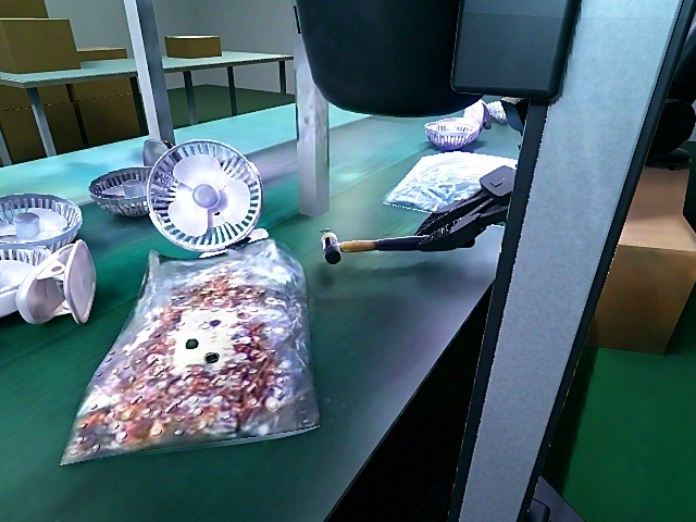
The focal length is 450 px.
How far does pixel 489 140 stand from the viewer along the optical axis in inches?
54.94

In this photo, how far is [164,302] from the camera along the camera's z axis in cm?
55.4

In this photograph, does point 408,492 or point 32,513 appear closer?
point 32,513

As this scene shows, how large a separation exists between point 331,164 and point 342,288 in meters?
0.600

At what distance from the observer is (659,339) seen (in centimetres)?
165.8

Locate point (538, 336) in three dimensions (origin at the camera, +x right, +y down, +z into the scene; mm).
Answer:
(191, 76, 454)

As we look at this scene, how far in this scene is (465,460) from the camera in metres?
0.583

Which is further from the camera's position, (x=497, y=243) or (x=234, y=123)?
(x=234, y=123)

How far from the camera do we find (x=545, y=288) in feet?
1.413

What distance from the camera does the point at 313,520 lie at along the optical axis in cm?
34.0

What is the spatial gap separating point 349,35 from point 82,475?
0.427m

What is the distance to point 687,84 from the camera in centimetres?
57.9

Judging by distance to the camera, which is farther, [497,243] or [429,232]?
[497,243]

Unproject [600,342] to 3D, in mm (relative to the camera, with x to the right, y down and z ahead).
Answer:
(950, 304, 1707)

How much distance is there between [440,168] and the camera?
3.396ft

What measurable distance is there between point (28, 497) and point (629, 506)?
134.0 centimetres

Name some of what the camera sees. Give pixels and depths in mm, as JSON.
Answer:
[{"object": "dark handled hammer", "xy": [393, 245], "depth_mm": 662}, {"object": "pale fan", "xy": [477, 110], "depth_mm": 1285}]

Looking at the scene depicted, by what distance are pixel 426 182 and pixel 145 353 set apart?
66.9cm
